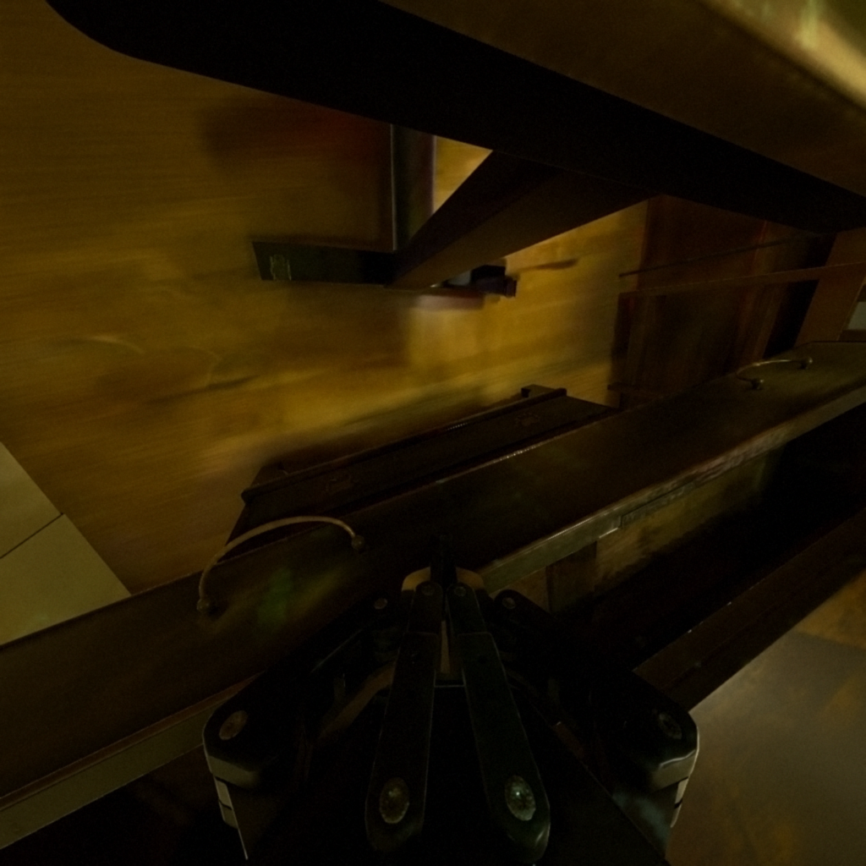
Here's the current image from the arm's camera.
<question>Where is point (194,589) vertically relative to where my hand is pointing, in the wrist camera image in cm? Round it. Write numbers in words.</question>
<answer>down four centimetres</answer>
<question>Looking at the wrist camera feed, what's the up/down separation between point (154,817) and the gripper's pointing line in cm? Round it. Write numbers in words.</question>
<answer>down twenty-five centimetres</answer>
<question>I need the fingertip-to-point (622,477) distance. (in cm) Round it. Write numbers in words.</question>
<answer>fifteen centimetres</answer>
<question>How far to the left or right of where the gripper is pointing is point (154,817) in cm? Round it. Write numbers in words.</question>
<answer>left twenty-three centimetres</answer>
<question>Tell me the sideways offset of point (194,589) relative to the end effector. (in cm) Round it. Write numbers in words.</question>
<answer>left seventeen centimetres</answer>
